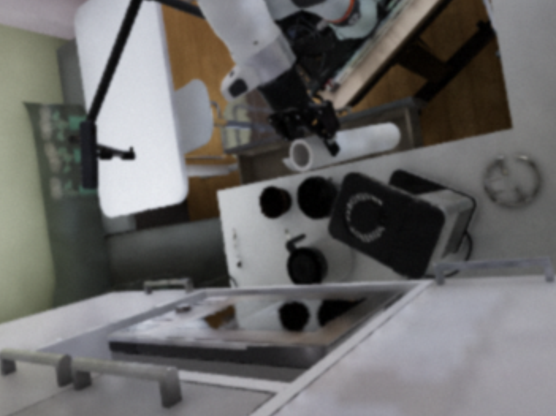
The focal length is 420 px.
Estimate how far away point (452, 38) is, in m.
2.061
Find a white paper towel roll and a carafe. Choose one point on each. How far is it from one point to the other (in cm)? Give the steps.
White paper towel roll: at (363, 143), depth ~ 81.9 cm
Carafe: at (333, 255), depth ~ 130.4 cm
Difference in the image plane ~ 29.9 cm
Depth difference = 130.4 - 81.9 = 48.5 cm
Distance = sqrt(difference in the image plane**2 + depth difference**2) = sqrt(29.9**2 + 48.5**2) = 57.0 cm
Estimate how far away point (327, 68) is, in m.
1.454
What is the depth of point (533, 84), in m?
1.076
